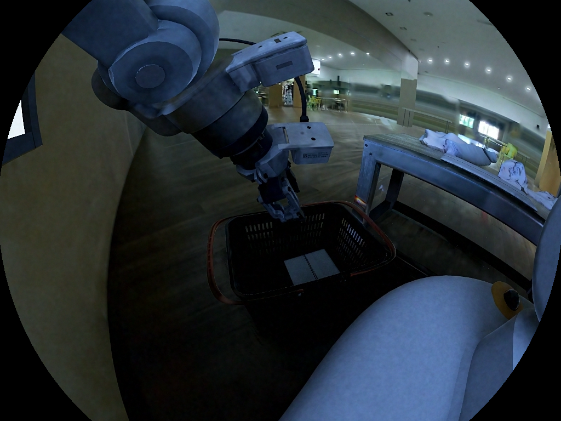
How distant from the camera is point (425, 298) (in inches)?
7.34

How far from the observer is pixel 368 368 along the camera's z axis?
132 mm

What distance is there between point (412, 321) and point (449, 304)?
0.069m

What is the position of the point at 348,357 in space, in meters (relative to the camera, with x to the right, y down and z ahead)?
(0.072, 0.154, 0.155)

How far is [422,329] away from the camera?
0.149 metres

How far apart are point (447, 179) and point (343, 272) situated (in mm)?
362

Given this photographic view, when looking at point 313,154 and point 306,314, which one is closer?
point 313,154

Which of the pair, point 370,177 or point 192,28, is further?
point 370,177

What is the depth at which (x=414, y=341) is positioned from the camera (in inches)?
5.50

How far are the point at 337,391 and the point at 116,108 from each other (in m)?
0.312

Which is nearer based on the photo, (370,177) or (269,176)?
(269,176)

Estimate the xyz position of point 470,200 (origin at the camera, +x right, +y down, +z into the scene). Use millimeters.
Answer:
(474, -25, 319)

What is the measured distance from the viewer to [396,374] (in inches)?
4.53

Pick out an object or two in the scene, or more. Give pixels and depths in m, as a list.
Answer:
- dark basket (267, 284): 0.528 m
- crumpled white towel (461, 148): 0.400 m

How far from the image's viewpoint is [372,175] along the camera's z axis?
1.806ft

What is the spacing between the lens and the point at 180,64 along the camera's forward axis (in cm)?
8.1

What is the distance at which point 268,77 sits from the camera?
0.384ft

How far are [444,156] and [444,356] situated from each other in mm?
472
